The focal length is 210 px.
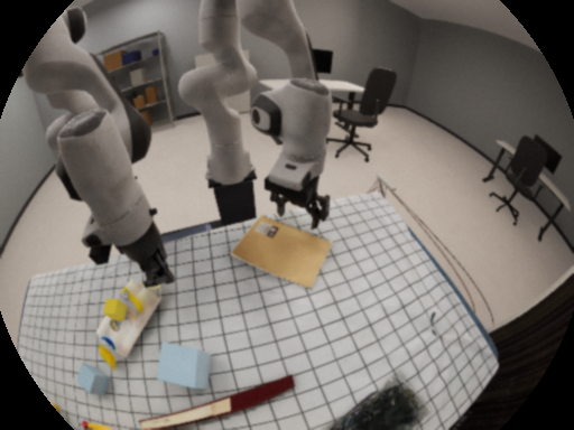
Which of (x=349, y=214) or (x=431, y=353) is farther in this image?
(x=349, y=214)

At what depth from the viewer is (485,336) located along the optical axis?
294 millimetres

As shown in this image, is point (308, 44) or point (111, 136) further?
point (308, 44)

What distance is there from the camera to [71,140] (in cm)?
12.2

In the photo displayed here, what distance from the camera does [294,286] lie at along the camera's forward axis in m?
0.434

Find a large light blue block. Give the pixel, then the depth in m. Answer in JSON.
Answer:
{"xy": [194, 371], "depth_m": 0.237}

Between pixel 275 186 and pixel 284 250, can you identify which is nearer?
pixel 275 186

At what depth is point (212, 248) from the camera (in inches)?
19.60

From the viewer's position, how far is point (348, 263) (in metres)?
0.479

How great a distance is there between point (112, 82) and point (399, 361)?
743 mm

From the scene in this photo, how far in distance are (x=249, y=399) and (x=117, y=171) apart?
393 millimetres

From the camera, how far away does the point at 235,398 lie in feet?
0.822

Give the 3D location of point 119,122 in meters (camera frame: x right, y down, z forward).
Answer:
(-0.261, -0.144, 0.228)

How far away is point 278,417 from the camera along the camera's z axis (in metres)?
0.238

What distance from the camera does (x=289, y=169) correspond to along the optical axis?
0.365m

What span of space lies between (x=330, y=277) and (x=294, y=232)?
15.0cm

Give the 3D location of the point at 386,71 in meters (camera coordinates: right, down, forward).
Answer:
(0.967, -1.405, 1.532)

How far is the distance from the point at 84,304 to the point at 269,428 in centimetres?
53.1

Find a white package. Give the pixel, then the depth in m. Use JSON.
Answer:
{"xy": [145, 298], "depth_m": 0.337}
